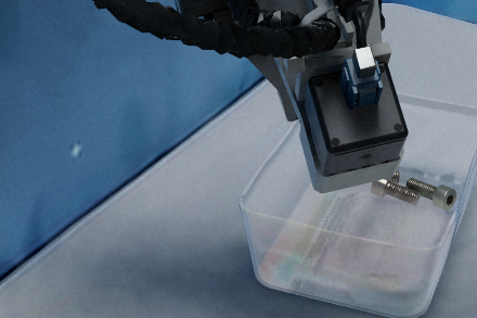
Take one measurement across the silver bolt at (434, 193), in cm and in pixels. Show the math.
Actual size ≈ 3.0 cm
Endpoints: (406, 182), (455, 201)
Size in the image = sqrt((455 - 406)^2 + (201 - 182)^2) = 53 px
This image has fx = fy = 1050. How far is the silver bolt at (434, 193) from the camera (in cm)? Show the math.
Distance from the camera = focal length * actual size / size in the image = 1050 * 3.0 / 53 = 59.4 cm
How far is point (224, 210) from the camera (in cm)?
58.2
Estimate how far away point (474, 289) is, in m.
0.54
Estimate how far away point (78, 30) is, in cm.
54.3
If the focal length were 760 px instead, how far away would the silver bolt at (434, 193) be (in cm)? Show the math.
Distance from the camera = focal length * actual size / size in the image = 760 * 3.0 / 53 = 43.0 cm
